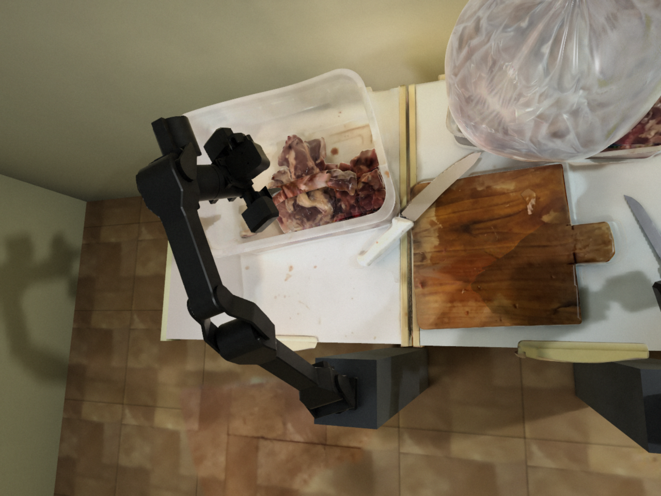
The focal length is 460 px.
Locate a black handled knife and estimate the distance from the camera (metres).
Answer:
(642, 218), 0.846 metres

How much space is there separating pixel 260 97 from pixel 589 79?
650mm

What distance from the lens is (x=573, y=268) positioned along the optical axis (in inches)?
33.27

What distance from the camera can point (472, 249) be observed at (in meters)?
0.912

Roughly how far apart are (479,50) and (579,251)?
42.2 centimetres

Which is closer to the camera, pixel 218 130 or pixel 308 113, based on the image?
pixel 218 130

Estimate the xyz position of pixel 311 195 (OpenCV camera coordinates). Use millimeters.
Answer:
(-43, -119, 1035)

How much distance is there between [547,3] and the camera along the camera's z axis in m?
0.603

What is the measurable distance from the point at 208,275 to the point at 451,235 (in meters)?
0.522

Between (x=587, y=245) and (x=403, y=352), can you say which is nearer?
(x=587, y=245)

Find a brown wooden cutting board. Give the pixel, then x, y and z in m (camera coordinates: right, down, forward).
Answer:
(464, 282), at (0.266, 0.069, 0.907)

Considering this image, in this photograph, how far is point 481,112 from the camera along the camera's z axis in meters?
0.671

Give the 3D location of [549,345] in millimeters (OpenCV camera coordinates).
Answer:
(413, 183, 861)

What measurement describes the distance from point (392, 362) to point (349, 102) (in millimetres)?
625

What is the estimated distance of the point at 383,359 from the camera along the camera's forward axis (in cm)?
103.0

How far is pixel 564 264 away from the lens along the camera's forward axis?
85.1cm

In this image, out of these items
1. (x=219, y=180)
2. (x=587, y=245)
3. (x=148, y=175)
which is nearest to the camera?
(x=148, y=175)

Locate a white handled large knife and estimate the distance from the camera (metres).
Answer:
(457, 171), 0.946 metres

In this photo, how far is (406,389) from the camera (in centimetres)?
126.7

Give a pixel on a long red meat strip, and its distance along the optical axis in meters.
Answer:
[324,179], 0.990 meters

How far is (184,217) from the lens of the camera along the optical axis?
0.618 metres
